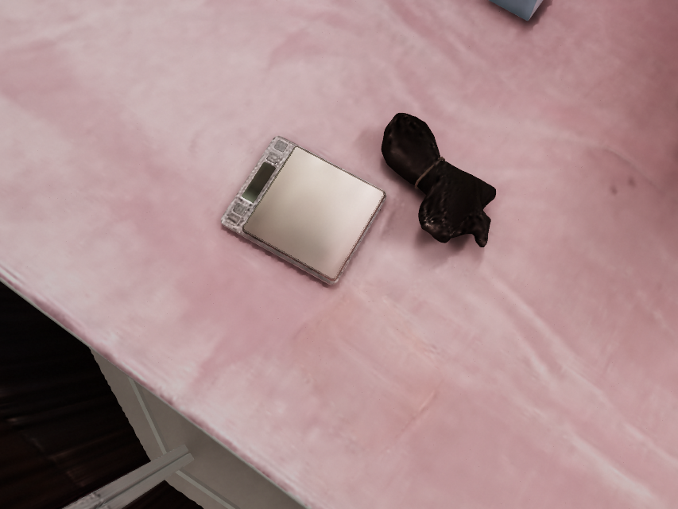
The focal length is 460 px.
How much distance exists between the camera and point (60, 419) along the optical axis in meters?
0.81

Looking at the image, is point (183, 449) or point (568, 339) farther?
point (183, 449)

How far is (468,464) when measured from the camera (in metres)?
0.40

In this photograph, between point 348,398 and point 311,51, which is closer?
point 348,398

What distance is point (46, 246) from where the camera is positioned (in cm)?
45.5

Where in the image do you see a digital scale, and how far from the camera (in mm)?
[301,230], 434 mm

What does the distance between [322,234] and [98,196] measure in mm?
225

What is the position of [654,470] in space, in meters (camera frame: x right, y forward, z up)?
(0.276, 0.398, -0.189)

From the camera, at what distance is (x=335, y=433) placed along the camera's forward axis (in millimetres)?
413

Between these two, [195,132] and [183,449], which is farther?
[183,449]

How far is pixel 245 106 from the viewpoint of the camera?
1.570 feet

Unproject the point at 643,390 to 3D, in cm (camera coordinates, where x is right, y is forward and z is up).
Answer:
(27.5, 41.1, -12.3)

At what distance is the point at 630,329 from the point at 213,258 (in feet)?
1.30

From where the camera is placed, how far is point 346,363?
42.4 centimetres

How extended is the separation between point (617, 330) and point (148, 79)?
0.52m

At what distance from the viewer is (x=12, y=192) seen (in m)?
0.47

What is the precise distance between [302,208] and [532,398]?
272 mm

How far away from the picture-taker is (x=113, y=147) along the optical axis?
0.47 meters
